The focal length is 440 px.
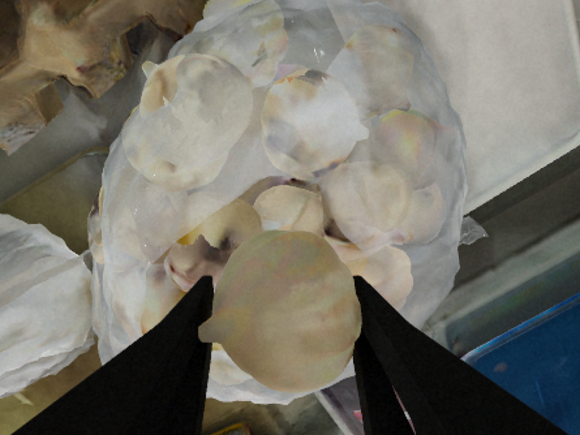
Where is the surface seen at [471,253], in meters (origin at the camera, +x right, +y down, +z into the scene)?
(0.134, 0.027, 0.330)

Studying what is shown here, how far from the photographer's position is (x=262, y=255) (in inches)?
4.53

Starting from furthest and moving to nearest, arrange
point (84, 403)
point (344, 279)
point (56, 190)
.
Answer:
point (56, 190), point (344, 279), point (84, 403)

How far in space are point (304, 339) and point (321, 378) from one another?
15 mm

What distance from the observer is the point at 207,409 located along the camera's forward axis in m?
0.359

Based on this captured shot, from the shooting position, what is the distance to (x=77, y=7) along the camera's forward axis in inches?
6.74

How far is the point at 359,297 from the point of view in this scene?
0.125 meters

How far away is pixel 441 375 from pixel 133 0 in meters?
0.178

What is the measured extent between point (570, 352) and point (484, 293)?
75 mm

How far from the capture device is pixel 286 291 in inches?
4.31

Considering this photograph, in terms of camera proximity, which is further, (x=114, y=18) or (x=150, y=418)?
(x=114, y=18)

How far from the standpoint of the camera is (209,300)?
12.9 centimetres

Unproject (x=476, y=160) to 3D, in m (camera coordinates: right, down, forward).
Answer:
(0.129, -0.039, 0.309)

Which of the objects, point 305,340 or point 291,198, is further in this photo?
point 291,198

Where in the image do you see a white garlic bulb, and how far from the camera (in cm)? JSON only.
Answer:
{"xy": [303, 345], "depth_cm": 10.8}

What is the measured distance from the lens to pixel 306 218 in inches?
8.35

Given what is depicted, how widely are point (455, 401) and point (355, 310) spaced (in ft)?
0.144

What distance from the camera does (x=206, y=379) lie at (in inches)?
5.01
